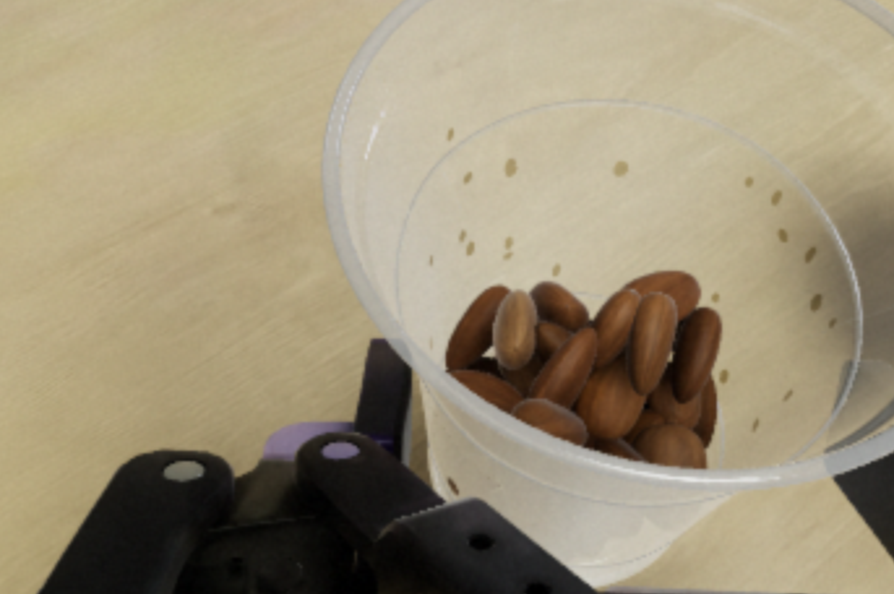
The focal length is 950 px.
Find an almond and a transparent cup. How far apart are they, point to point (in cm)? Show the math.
Almond: pixel (634, 319), depth: about 19.3 cm
Transparent cup: pixel (689, 37), depth: about 17.1 cm
Difference in the image plane: about 5.1 cm
Depth difference = 19.3 - 17.1 = 2.2 cm
Distance = sqrt(difference in the image plane^2 + depth difference^2) = sqrt(5.1^2 + 2.2^2) = 5.6 cm
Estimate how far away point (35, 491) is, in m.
0.345
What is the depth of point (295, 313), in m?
0.383
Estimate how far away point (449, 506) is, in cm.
10.0
